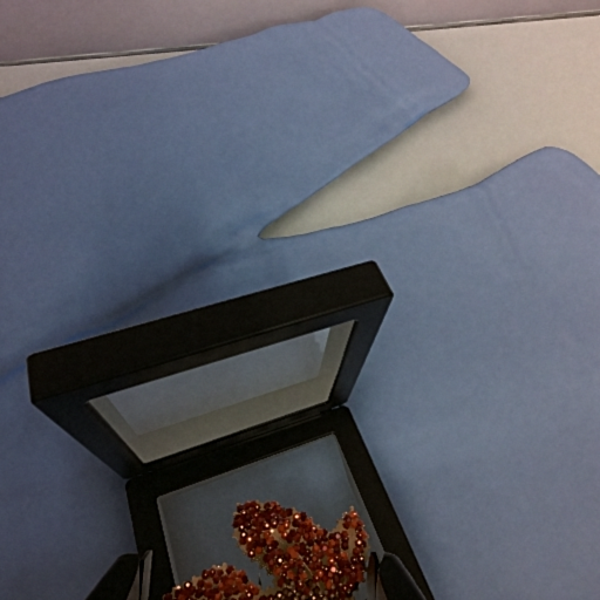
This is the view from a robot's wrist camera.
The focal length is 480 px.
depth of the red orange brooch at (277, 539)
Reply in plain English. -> From the lens, the red orange brooch at (277, 539) is about 95 millimetres away.
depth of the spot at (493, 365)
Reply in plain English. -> From the lens, the spot at (493, 365) is about 171 millimetres away.
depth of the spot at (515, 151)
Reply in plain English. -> From the lens, the spot at (515, 151) is about 243 millimetres away.
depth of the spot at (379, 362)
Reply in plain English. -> From the lens, the spot at (379, 362) is about 167 millimetres away.
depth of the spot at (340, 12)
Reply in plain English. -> From the lens, the spot at (340, 12) is about 285 millimetres away.
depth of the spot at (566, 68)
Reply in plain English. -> From the lens, the spot at (566, 68) is about 284 millimetres away.
